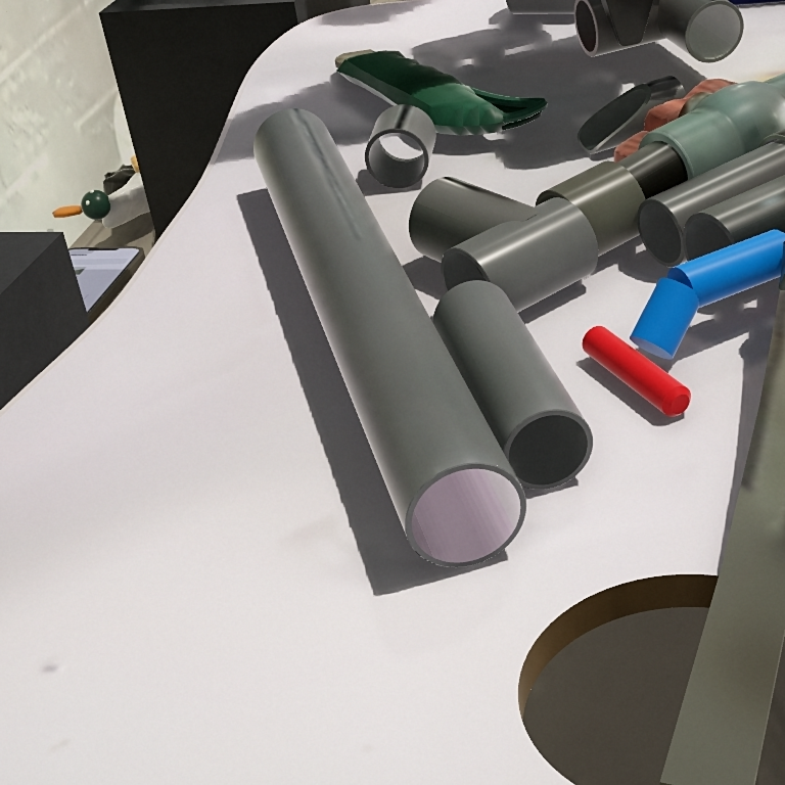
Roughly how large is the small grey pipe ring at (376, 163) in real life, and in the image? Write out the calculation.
True size: about 3.9 cm
Opposite edges: (387, 186), (414, 106)
Size in pixels = sqrt((414 - 387)^2 + (186 - 106)^2) = 84 px
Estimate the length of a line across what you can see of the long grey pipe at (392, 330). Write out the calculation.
True size: about 3.5 cm
Opposite edges: (335, 359), (427, 313)
Size in pixels = sqrt((427 - 335)^2 + (359 - 313)^2) = 103 px
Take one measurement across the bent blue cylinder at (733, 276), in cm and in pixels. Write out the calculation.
True size: about 1.6 cm
Opposite edges: (723, 248), (739, 292)
Size in pixels = sqrt((739 - 723)^2 + (292 - 248)^2) = 47 px
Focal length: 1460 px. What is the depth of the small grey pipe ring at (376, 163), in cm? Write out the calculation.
Depth = focal length * true size / size in pixels = 1460 * 3.9 / 84 = 67.8 cm
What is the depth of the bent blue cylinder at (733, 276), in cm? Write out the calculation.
Depth = focal length * true size / size in pixels = 1460 * 1.6 / 47 = 49.7 cm
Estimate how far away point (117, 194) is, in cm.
126.9
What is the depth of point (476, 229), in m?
0.543
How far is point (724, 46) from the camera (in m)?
0.690
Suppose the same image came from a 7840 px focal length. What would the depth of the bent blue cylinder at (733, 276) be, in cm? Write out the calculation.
Depth = focal length * true size / size in pixels = 7840 * 1.6 / 47 = 266.9 cm
